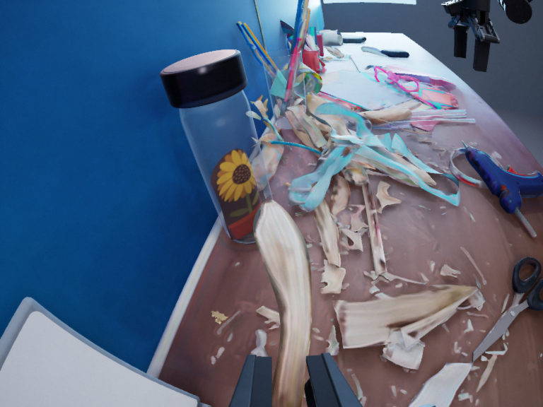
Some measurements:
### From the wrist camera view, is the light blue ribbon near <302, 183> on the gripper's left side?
nope

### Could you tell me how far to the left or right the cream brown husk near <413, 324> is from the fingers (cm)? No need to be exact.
Something like 10 cm right.

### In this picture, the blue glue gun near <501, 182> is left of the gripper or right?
Right for the blue glue gun near <501, 182>.

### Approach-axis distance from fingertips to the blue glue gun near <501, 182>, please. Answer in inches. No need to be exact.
Approx. 5 in.

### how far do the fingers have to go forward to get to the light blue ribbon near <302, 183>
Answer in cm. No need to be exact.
Around 19 cm forward.

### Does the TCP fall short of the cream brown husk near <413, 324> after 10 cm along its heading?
nope

